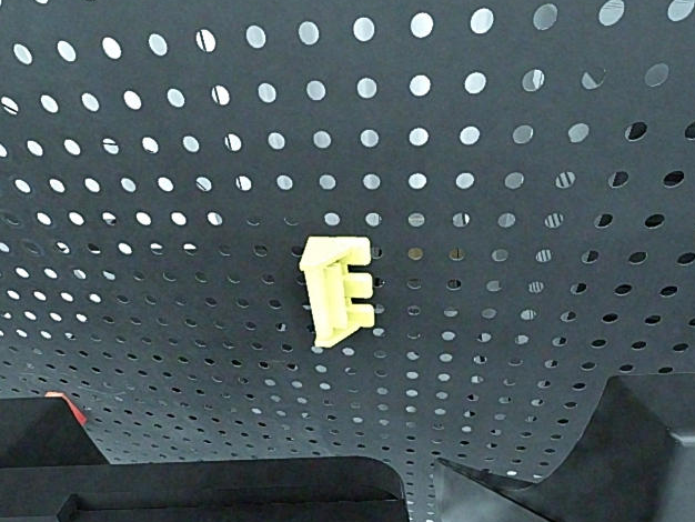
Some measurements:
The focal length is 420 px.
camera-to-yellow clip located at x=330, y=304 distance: 17 centimetres
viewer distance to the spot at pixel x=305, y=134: 14 centimetres
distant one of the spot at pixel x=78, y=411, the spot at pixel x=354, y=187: The spot at pixel x=78, y=411
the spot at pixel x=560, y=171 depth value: 14 centimetres
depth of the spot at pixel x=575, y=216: 14 centimetres
